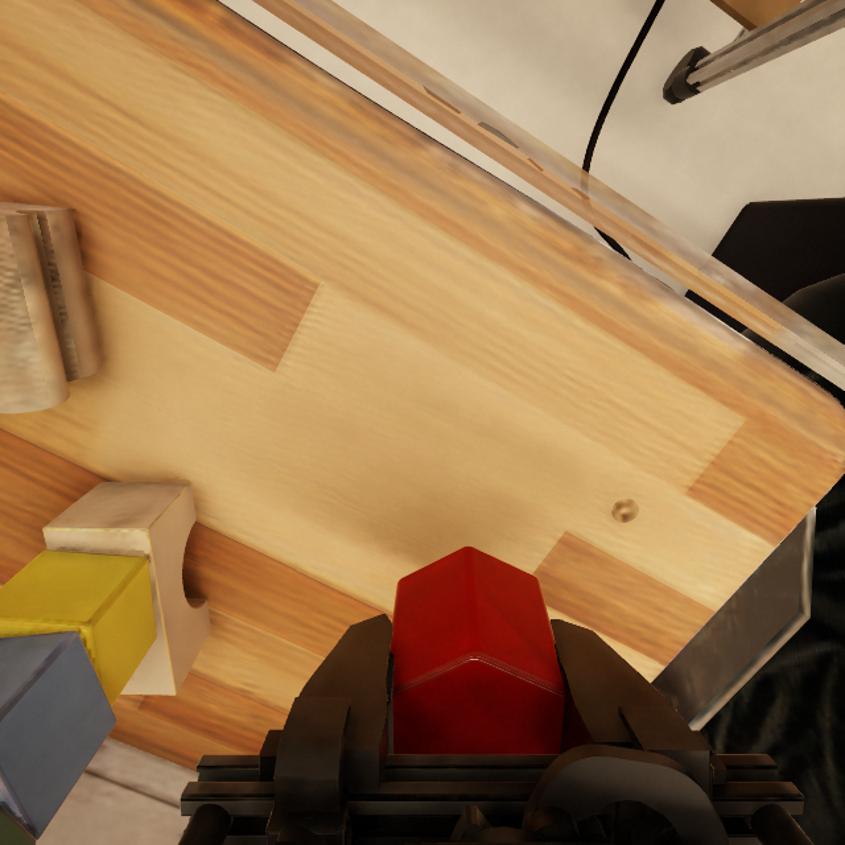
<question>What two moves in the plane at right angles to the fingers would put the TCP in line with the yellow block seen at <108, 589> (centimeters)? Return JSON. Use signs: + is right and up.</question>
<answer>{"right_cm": -9, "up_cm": 2}</answer>
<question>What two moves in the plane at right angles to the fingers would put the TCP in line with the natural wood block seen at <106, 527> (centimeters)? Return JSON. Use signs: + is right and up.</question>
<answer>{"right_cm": -10, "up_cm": 3}</answer>
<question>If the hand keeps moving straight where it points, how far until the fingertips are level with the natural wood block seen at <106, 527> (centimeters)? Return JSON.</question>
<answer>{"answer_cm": 2}</answer>
